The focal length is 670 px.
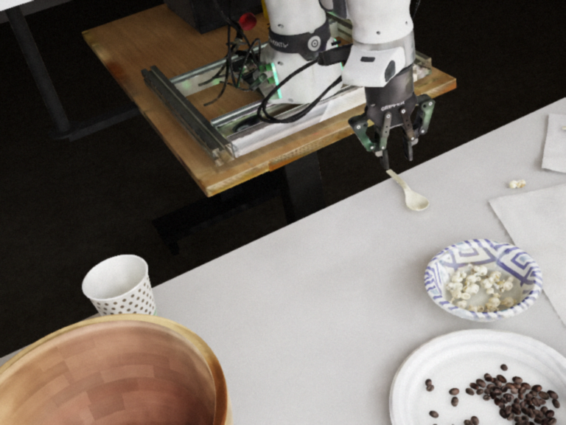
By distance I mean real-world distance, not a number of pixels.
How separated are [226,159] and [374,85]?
0.44 meters

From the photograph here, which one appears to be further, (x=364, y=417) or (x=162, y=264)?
(x=162, y=264)

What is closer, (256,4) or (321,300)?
(321,300)

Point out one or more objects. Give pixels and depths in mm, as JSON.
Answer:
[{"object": "paper cup", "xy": [128, 277], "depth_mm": 940}, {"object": "cream spoon", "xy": [418, 200], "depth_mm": 1085}, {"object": "white plate", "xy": [523, 359], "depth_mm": 800}]

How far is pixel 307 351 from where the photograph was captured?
87.8 cm

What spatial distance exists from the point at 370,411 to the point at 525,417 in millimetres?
174

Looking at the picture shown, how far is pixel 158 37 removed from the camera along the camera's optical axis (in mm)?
1907

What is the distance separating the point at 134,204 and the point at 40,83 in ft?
4.27

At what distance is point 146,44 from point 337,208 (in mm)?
1020

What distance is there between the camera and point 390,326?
0.89 metres

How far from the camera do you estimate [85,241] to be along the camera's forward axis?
2604mm

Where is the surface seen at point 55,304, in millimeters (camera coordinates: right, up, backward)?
(-798, -322, -2336)

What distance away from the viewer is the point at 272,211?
254.4cm

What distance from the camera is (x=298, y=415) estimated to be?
2.630 ft

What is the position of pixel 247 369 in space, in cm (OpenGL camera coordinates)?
(-4.6, -20.5, -87.2)

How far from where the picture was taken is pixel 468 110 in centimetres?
287.2

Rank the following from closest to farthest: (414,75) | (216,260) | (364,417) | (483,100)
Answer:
(364,417)
(216,260)
(414,75)
(483,100)

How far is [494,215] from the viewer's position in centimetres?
102.7
